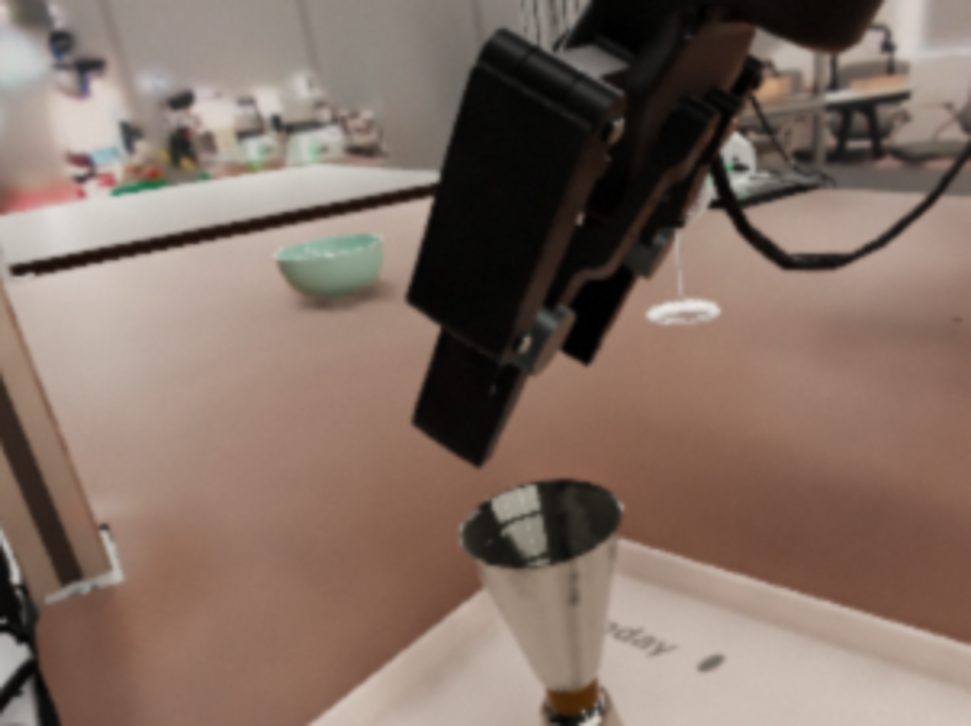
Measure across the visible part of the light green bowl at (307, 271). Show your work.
Real span ~ 11.9 cm
Edges: (283, 274), (382, 260)
Span in the image = sqrt((382 - 283)**2 + (274 - 260)**2) = 100 px
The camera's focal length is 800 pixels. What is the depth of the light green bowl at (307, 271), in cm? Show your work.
Distance from the camera = focal length * real span / span in the image = 800 * 11.9 / 100 = 95.2 cm
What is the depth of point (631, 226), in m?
0.176
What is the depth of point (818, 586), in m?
0.379
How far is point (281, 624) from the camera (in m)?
0.398
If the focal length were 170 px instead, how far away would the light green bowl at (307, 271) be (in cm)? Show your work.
Distance from the camera = focal length * real span / span in the image = 170 * 11.9 / 100 = 20.2 cm
